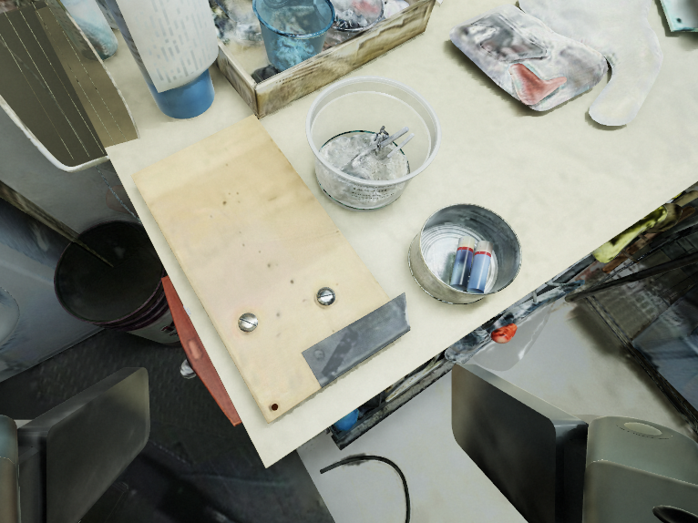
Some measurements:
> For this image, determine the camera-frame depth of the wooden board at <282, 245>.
Depth: 29.1 centimeters.
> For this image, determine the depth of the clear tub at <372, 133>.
Depth: 36.8 centimeters.
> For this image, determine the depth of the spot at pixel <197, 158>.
Depth: 31.2 centimeters.
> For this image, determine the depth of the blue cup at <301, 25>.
Depth: 38.3 centimeters.
